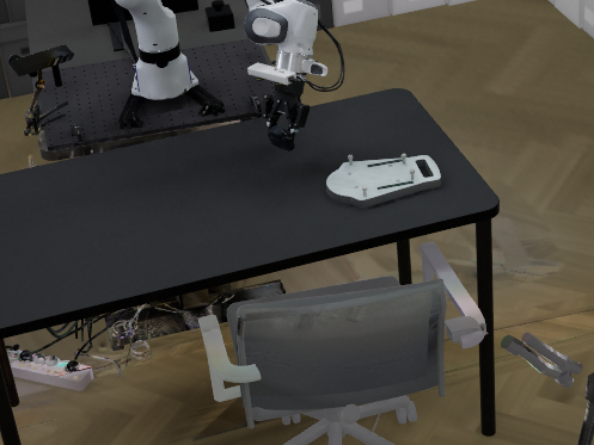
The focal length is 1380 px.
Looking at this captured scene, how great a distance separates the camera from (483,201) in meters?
3.32

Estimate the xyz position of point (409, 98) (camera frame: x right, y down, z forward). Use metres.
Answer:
(0.308, -0.341, 3.783)

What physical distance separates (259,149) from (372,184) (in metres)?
0.38

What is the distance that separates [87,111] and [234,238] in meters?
0.81

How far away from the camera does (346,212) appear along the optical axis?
3.33 metres

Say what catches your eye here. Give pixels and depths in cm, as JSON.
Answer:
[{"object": "thick white plate", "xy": [372, 186], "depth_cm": 337.3}]

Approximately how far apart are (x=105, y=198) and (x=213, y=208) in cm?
28.8

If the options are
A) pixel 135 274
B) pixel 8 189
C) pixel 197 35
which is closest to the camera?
pixel 135 274

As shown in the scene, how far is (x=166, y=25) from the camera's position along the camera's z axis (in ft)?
12.21

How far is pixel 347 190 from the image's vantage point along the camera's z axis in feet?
11.05

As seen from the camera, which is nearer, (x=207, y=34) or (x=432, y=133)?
(x=432, y=133)

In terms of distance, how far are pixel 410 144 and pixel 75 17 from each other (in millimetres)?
1410

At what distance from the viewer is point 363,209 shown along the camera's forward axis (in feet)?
10.93

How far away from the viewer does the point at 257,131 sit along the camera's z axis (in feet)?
12.14

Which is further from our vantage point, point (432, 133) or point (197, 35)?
point (197, 35)

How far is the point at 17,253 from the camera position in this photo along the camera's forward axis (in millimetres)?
3307

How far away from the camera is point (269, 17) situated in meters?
3.38

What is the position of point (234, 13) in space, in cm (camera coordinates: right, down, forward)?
(-19.7, -66.3, 437.6)
